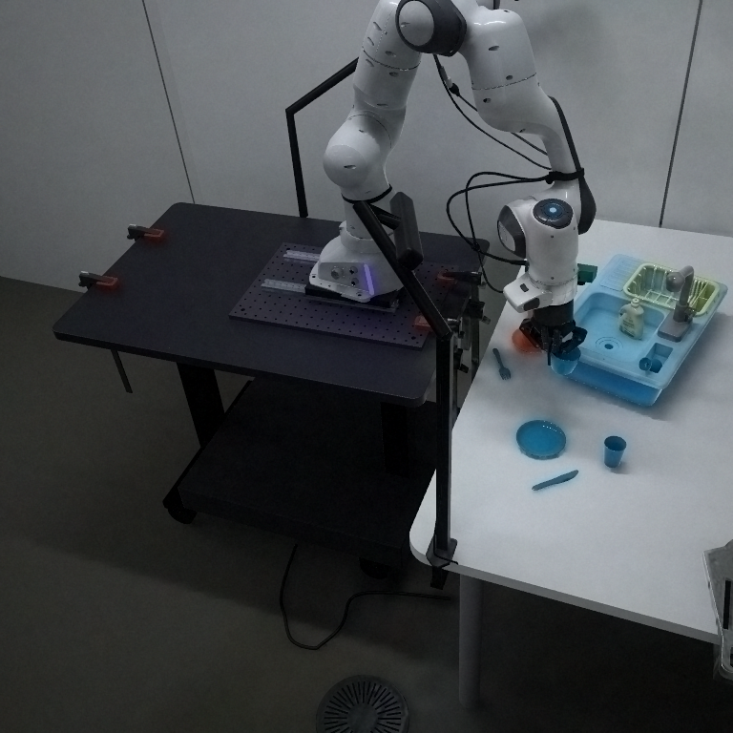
(1) Tell me the distance between the camera and the yellow-green dish rack near 664,270.
Solution: That's 188 centimetres.
(2) Farther one, the blue plate near 535,440 or point 484,300?
Solution: Point 484,300, by depth.
(3) Could you estimate how far point 728,231 is from the camera?
Solution: The depth is 214 centimetres.
(4) Quick one: depth of the small blue cup near 616,454?
Solution: Looks like 155 centimetres.
(5) How far away does point 44,512 sit from the point where this was shot?
Solution: It's roughly 246 centimetres from the lens.
(6) Point 252,286 and point 558,438: which one is nearer to the camera?
Solution: That's point 558,438.
(7) What depth does the camera see point 708,419 at?
Solution: The camera is 166 centimetres from point 708,419.
